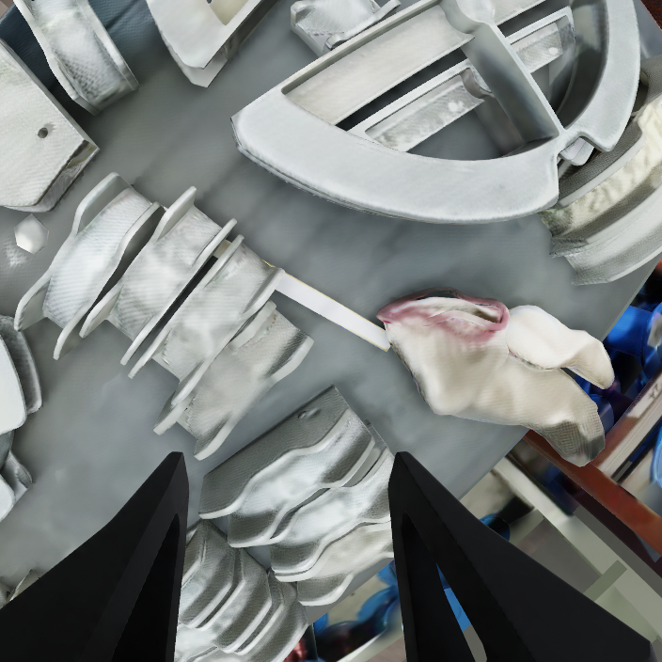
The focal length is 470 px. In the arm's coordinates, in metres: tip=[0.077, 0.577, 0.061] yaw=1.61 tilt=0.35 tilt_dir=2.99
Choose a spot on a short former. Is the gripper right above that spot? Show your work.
Short former: at (243, 292)
Spot straight below the gripper: (262, 346)
Gap right in the picture ≈ -0.010 m
Gap up in the picture ≈ 0.027 m
Picture right, in the arm's axes = (cos(yaw), sin(yaw)) = (cos(1.61), sin(1.61)) = (-0.039, 0.999)
Picture up, in the arm's axes = (-sin(yaw), cos(yaw)) = (-0.999, -0.039)
Move = gap right × picture right + gap up × picture up = -0.010 × (-0.039, 0.999) + 0.027 × (-0.999, -0.039) = (-0.027, -0.011) m
Goal = tip + move = (0.077, 0.577) + (-0.027, -0.011) = (0.050, 0.566) m
Length of the move = √((-0.027)² + (-0.011)²) = 0.029 m
Lined up (within 0.02 m)? 0.029 ≥ 0.02, so no
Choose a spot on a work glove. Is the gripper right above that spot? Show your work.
Work glove: at (456, 345)
Spot straight below the gripper: (262, 346)
Gap right in the picture ≈ 0.106 m
Gap up in the picture ≈ 0.000 m
Picture right, in the arm's axes = (cos(yaw), sin(yaw)) = (cos(1.61), sin(1.61)) = (-0.039, 0.999)
Picture up, in the arm's axes = (-sin(yaw), cos(yaw)) = (-0.999, -0.039)
Move = gap right × picture right + gap up × picture up = 0.106 × (-0.039, 0.999) + 0.000 × (-0.999, -0.039) = (-0.004, 0.106) m
Goal = tip + move = (0.077, 0.577) + (-0.004, 0.106) = (0.073, 0.683) m
Length of the move = √((-0.004)² + 0.106²) = 0.106 m
Lined up (within 0.02 m)? 0.106 ≥ 0.02, so no
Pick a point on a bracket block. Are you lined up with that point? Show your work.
Bracket block: at (21, 120)
Spot straight below the gripper: (262, 346)
Gap right in the picture ≈ -0.126 m
Gap up in the picture ≈ 0.125 m
Picture right, in the arm's axes = (cos(yaw), sin(yaw)) = (cos(1.61), sin(1.61)) = (-0.039, 0.999)
Picture up, in the arm's axes = (-sin(yaw), cos(yaw)) = (-0.999, -0.039)
Move = gap right × picture right + gap up × picture up = -0.126 × (-0.039, 0.999) + 0.125 × (-0.999, -0.039) = (-0.120, -0.131) m
Goal = tip + move = (0.077, 0.577) + (-0.120, -0.131) = (-0.043, 0.446) m
Length of the move = √((-0.120)² + (-0.131)²) = 0.178 m
Lined up (within 0.02 m)? 0.178 ≥ 0.02, so no
